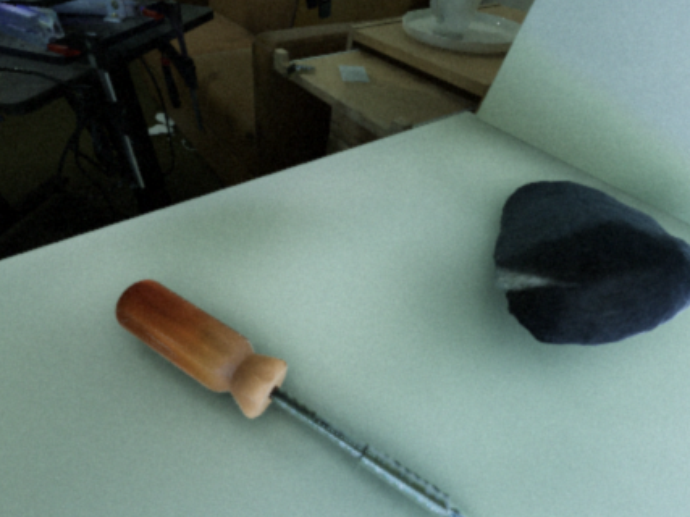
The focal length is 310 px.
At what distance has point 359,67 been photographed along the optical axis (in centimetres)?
73.5

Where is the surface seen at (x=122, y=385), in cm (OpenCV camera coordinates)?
(-11.5, 6.6, 12.9)

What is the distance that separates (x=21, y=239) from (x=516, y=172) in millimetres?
1661

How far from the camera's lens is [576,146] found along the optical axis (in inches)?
14.27

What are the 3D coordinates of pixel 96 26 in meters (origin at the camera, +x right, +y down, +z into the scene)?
(-0.490, -0.438, 0.558)

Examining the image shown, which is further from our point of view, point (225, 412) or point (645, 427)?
point (645, 427)

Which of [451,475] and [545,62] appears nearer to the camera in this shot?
[451,475]

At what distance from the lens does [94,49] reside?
443mm

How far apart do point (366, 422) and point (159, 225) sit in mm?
192

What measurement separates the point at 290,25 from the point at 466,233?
1608mm

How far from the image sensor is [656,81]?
1.032ft

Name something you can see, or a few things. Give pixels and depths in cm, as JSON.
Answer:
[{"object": "screwdriver", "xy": [207, 346], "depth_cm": 12.5}, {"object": "open wooden drawer", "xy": [409, 100], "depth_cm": 64.6}]

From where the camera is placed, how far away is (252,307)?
0.178 metres

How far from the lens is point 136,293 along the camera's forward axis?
0.135 metres

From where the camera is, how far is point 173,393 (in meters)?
0.133

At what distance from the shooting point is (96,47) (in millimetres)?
442

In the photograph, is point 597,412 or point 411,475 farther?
point 597,412
